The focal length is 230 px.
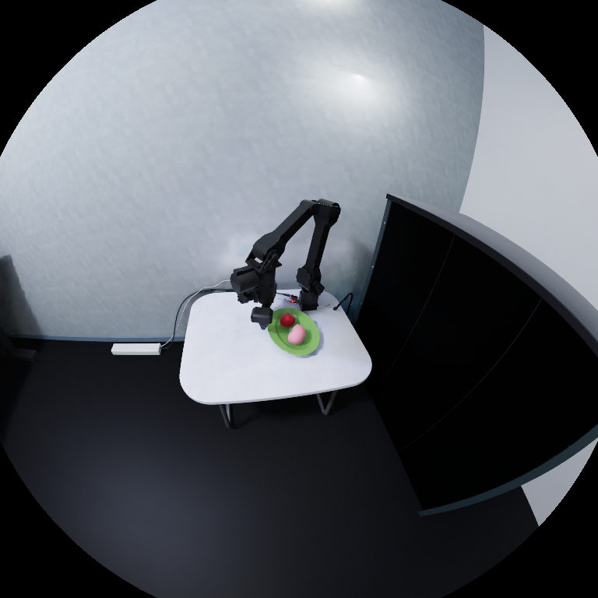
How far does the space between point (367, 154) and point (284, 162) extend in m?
0.330

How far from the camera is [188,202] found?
711 millimetres

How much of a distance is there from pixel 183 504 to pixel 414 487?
81.6 cm

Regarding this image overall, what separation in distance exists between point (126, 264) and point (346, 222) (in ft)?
3.151

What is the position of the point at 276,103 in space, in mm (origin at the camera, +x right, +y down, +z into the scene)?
(-75, -661, 568)

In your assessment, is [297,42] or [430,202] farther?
[430,202]

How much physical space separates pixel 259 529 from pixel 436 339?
2.677 ft

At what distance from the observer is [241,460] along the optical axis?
2.164 feet

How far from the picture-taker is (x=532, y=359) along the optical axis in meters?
0.272

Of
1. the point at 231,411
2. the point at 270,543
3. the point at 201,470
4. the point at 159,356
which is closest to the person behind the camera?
the point at 270,543

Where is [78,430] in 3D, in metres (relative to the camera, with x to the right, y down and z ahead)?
(-0.957, 0.572, 0.530)

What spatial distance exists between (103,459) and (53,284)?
0.881m

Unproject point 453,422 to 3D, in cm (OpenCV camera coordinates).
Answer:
(42.9, 34.3, 46.6)

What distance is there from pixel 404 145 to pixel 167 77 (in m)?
0.940

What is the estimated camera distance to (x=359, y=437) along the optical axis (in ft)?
2.556

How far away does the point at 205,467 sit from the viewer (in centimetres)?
60.9

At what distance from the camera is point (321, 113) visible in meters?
0.615

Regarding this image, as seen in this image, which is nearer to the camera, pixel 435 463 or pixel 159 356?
pixel 435 463

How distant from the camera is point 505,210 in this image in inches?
27.14

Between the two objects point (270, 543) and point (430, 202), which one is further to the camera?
point (430, 202)

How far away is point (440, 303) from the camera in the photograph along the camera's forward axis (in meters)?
0.548

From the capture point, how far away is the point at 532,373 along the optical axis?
0.269 meters

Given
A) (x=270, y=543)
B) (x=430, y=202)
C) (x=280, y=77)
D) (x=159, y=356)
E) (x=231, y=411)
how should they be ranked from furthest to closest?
1. (x=159, y=356)
2. (x=430, y=202)
3. (x=231, y=411)
4. (x=280, y=77)
5. (x=270, y=543)
